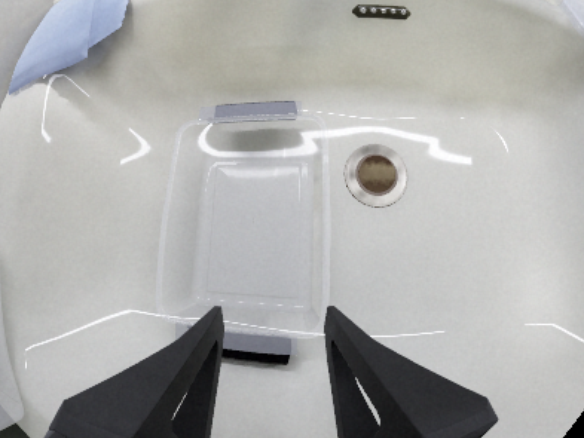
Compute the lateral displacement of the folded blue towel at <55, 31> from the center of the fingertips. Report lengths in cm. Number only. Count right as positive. -20.9
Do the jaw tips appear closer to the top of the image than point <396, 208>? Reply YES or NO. NO
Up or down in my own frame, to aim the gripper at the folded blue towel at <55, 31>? up
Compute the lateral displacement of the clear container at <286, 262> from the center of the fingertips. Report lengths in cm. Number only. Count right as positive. 1.1
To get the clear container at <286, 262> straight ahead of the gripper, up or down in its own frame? down
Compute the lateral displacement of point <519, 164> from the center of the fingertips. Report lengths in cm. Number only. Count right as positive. 25.9
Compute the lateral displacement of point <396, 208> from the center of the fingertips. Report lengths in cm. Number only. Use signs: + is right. 10.8
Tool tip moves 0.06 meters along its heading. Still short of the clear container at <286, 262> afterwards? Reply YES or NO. YES
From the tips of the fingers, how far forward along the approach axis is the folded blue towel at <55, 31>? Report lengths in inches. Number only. 4.6
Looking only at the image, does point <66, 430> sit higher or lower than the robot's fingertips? lower
